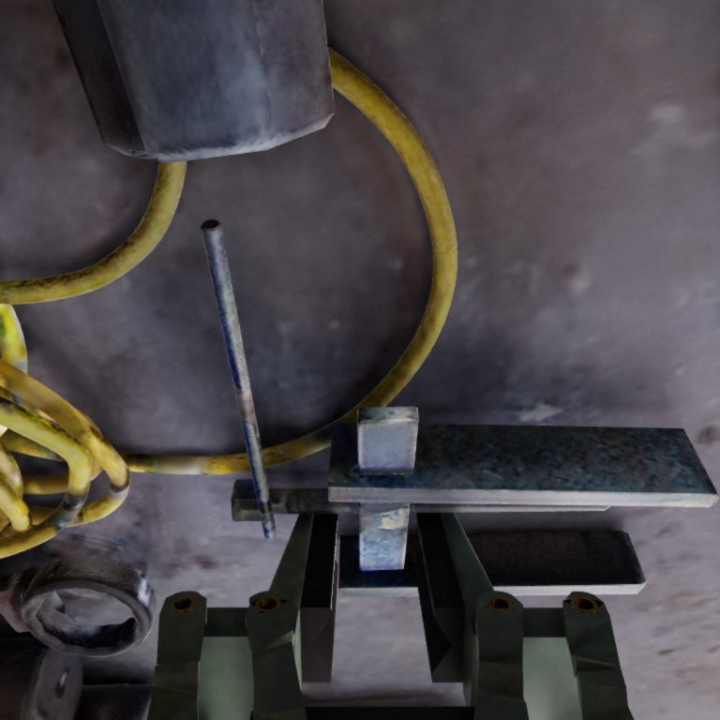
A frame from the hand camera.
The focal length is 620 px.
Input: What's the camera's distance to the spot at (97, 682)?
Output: 29.2 cm
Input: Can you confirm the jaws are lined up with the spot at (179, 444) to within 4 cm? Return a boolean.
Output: false
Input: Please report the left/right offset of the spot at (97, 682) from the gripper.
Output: left: 13.0 cm
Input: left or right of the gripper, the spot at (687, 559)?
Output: right
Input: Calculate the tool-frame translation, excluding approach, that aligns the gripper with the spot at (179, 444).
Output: left: 6.4 cm / up: 3.1 cm
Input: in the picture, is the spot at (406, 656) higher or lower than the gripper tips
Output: lower
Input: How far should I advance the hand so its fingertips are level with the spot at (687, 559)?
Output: 3.0 cm
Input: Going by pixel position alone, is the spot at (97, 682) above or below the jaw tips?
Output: below
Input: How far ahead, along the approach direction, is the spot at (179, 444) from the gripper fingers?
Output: 0.8 cm
